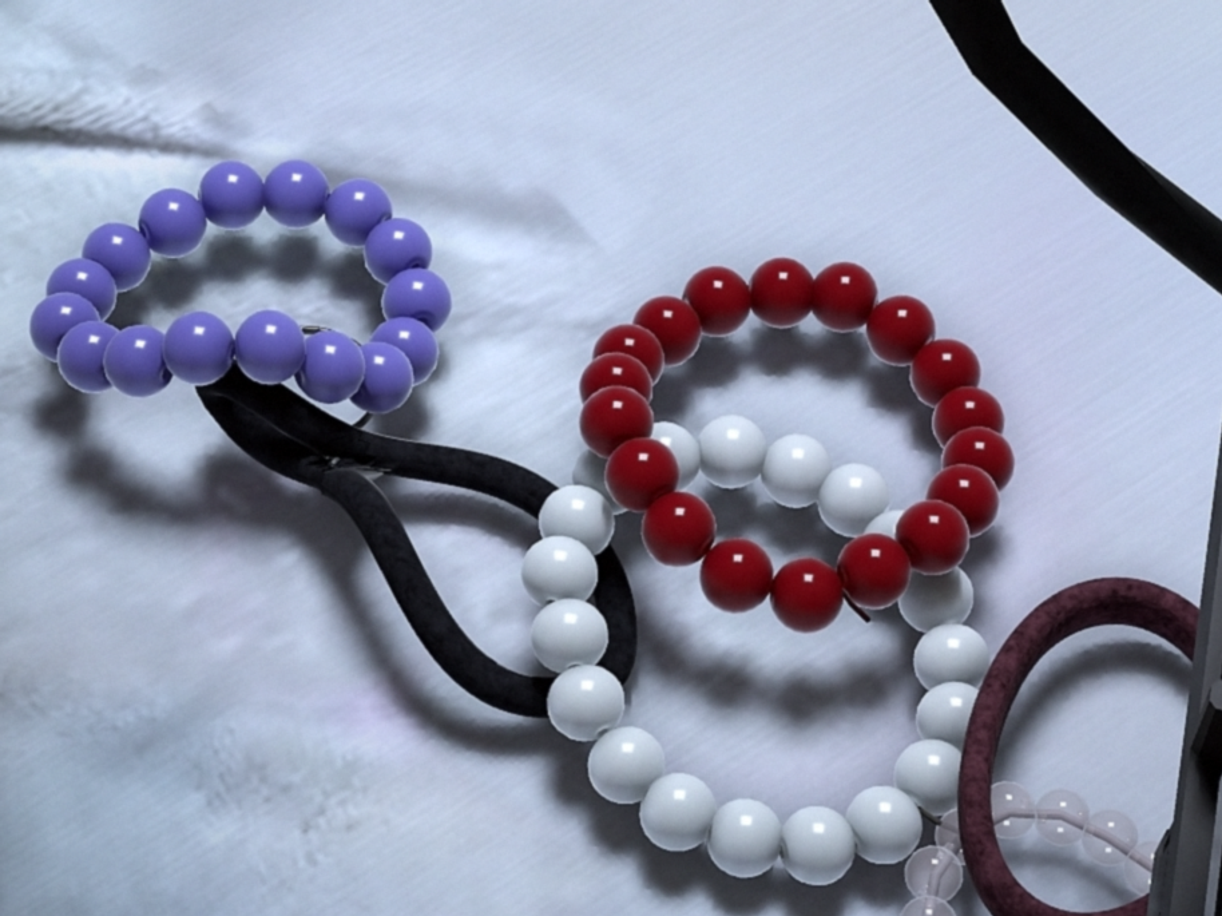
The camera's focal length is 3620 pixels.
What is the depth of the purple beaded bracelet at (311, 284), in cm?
51.3
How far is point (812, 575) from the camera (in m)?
0.478
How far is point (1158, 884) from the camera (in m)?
0.315
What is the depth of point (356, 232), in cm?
52.2
